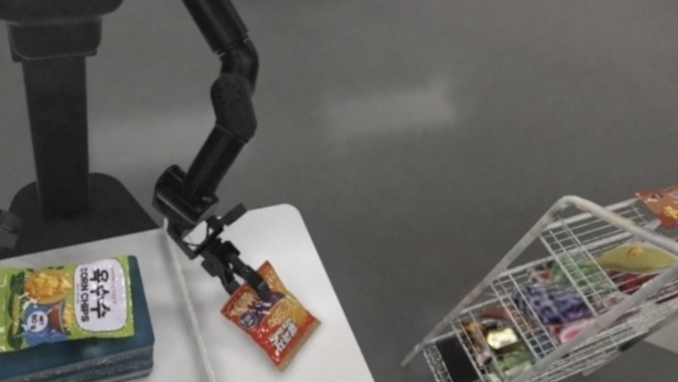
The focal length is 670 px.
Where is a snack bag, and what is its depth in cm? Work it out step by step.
Pixel: (285, 336)
Edge pixels: (241, 284), (303, 345)
Apparent span = √((303 − 241)² + (345 − 284)²) = 87 px
True span ≈ 19.6 cm
Distance = focal length × true span ÷ apparent span = 670 × 19.6 ÷ 87 = 150.9 cm
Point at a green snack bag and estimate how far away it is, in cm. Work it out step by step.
Pixel: (47, 316)
Edge pixels: (58, 266), (65, 340)
Apparent span = √((65 − 58)² + (340 − 266)²) = 74 px
True span ≈ 14.7 cm
Distance = focal length × true span ÷ apparent span = 670 × 14.7 ÷ 74 = 133.1 cm
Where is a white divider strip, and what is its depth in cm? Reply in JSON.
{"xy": [167, 239], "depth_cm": 161.2}
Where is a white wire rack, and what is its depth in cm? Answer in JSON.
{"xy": [663, 280], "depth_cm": 132.5}
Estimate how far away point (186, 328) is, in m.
1.49
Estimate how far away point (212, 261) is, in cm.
146.6
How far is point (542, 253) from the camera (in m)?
2.78
